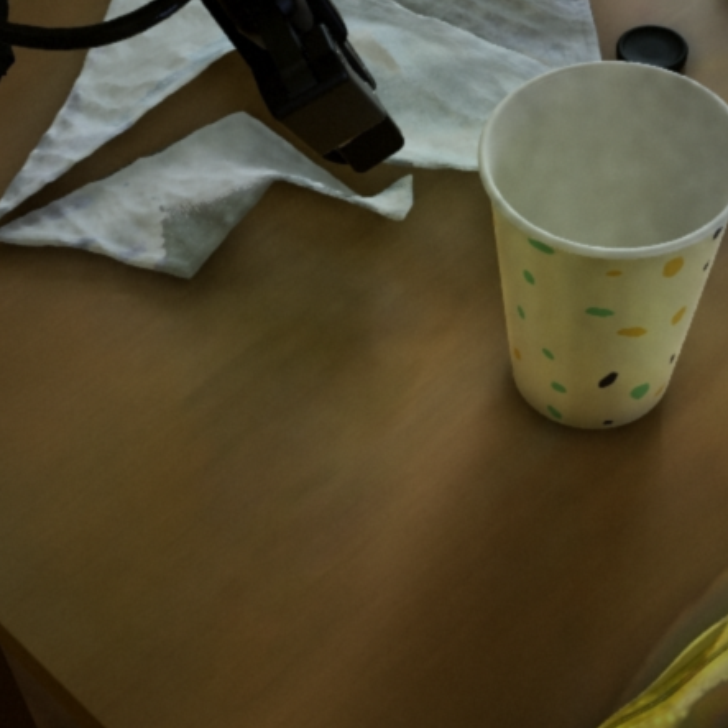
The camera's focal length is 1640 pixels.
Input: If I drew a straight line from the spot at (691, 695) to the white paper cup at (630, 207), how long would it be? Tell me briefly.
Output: Estimated: 19.2 centimeters.
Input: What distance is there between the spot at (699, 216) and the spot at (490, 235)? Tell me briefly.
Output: roughly 11.3 centimeters
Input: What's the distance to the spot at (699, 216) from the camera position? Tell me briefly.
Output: Roughly 57.9 centimeters.
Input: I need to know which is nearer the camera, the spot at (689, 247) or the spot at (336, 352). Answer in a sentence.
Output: That would be the spot at (689, 247).
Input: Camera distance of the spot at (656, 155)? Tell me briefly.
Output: Looks like 58.4 centimeters.
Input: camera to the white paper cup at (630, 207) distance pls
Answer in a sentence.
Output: It's 60.4 centimeters away.
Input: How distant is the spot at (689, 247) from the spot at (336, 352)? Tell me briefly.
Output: Best guess: 16.6 centimeters.
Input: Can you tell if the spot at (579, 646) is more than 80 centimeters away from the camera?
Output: No
